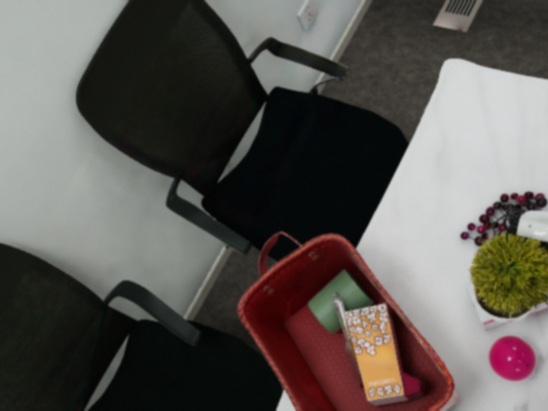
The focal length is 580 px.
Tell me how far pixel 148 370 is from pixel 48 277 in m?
0.404

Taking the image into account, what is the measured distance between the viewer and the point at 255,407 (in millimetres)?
1479

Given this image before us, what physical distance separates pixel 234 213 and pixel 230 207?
2.6 cm

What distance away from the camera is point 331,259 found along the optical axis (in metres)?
1.160

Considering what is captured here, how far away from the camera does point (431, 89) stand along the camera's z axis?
214.7 centimetres

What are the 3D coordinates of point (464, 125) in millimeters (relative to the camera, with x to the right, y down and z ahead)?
(416, -174, 1259)

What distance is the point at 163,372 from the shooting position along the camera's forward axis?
160.9 centimetres

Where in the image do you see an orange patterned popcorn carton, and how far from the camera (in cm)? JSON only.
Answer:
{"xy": [387, 376], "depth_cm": 103.4}

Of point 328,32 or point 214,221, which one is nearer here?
point 214,221

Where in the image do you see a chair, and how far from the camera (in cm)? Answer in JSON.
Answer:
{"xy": [173, 87], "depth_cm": 155.0}

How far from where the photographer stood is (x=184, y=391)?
1563 mm

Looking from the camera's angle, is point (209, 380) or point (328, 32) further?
point (328, 32)

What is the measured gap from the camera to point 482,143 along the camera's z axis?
1.229 metres

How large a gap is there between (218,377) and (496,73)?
1.027m

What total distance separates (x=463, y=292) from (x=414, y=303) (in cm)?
9.6

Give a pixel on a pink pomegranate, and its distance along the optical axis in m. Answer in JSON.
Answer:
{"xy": [510, 350], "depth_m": 0.988}

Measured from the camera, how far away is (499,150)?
1209 millimetres

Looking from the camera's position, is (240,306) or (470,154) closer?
(240,306)

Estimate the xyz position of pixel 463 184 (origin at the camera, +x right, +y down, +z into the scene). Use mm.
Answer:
(398, -44, 1210)

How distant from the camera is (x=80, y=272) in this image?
1.611 metres

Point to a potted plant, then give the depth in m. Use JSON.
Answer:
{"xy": [502, 278], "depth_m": 0.800}
